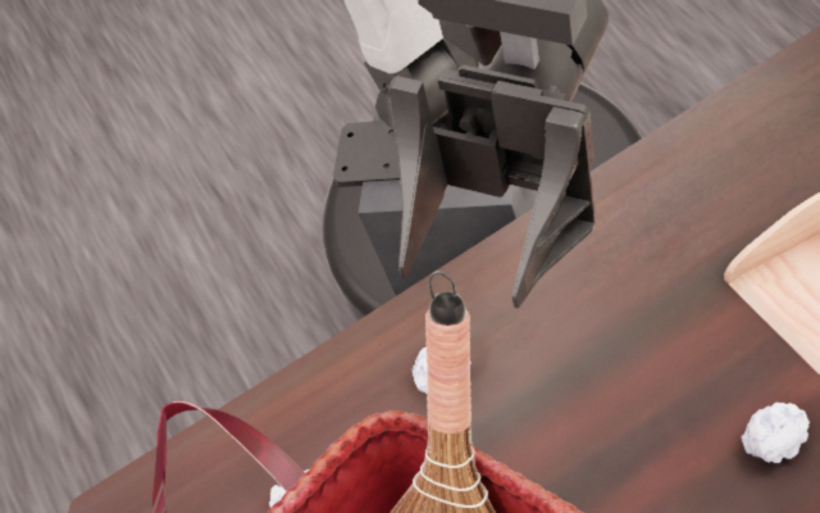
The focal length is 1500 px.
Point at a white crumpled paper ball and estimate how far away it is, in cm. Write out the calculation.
Location: (782, 426)
Edges: (764, 460), (789, 404)
Size in pixels = √((789 − 764)² + (460 − 404)²) = 61 px
Real size ≈ 4.5 cm
Distance from the camera = focal length × real size / size in pixels = 1500 × 4.5 / 61 = 110.7 cm
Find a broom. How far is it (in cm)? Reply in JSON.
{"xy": [438, 487], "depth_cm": 96.8}
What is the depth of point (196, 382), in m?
2.180
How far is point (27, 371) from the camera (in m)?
2.269
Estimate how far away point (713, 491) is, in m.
1.111
